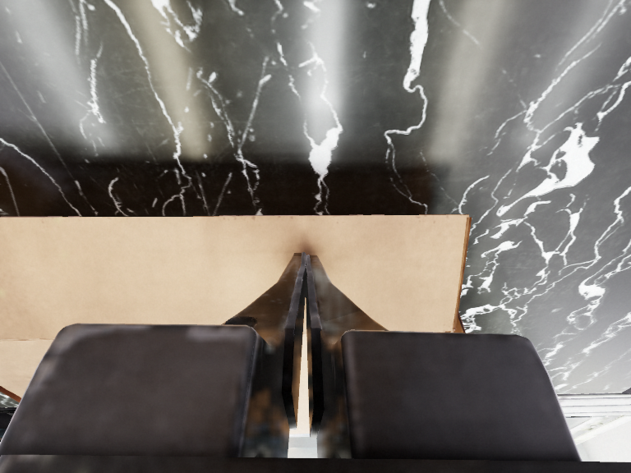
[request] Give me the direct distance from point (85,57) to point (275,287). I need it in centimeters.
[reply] 11.7 cm
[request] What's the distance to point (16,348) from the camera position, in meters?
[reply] 0.165 m
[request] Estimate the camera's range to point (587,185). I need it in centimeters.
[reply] 18.0 cm
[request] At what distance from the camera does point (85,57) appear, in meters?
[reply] 0.129 m
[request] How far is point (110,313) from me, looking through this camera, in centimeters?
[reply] 15.6 cm
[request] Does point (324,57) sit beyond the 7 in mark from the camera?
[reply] no
